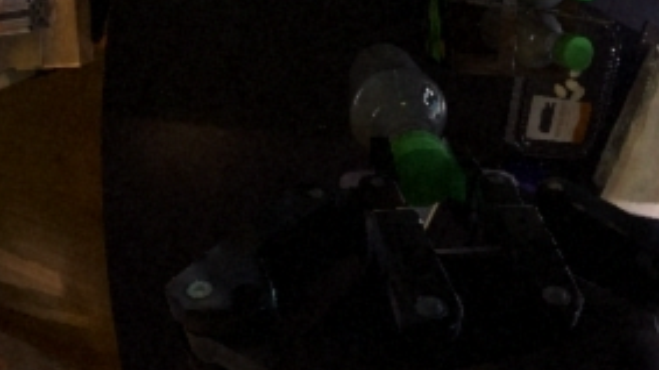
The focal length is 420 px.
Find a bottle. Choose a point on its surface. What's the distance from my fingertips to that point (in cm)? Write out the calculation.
Where the fingertips would meet: at (413, 157), depth ~ 17.2 cm
Bottle: at (417, 101), depth ~ 19.5 cm
Forward = object depth - fingertip depth = 19.5 - 17.2 = 2.3 cm
Right of the fingertips ~ 0.6 cm
Down from the fingertips ~ -2.6 cm
Total distance = sqrt(forward**2 + right**2 + down**2) = sqrt(2.3**2 + 0.6**2 + (-2.6)**2) = 3.5 cm
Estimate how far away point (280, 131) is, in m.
0.46
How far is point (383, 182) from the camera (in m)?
0.12
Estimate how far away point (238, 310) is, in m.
0.08
